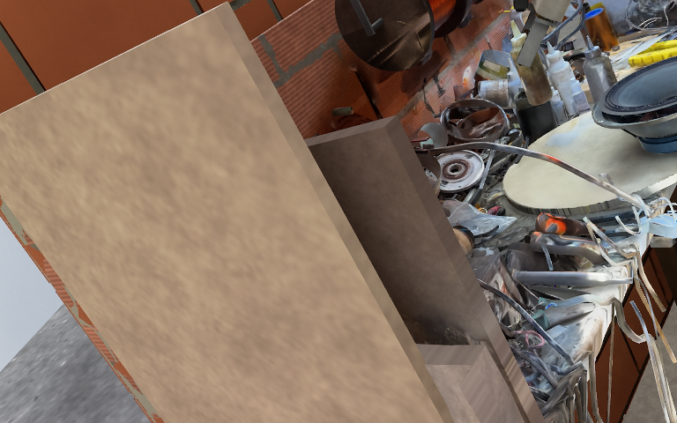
**how far is the yellowish-brown glue bottle @ (531,82) from the spot at pixel (618,415) in real life
(Unit: m)**
1.13 meters

**the camera and the yellowish-brown glue bottle @ (531,82) less than 0.86 meters apart? Reply YES or NO.**
NO

**In terms of depth, which comes first from the camera: the spot at pixel (633,345) or the spot at pixel (541,12)?**
the spot at pixel (541,12)

**What is the distance between the camera and the spot at pixel (96,18), in m?**
1.07 meters

**Along the viewing direction, how far away is the spot at pixel (545,144), in m?**
1.37 meters

**Which is closer: the spot at pixel (618,415), the spot at pixel (107,50)?**
the spot at pixel (107,50)

**Please tell me the depth of the spot at pixel (136,18) as seen from the camera. (Unit: m)**
1.12 meters

**Say how far the spot at pixel (96,18) is from the spot at pixel (136,18). (Unit: m)**
0.06 meters

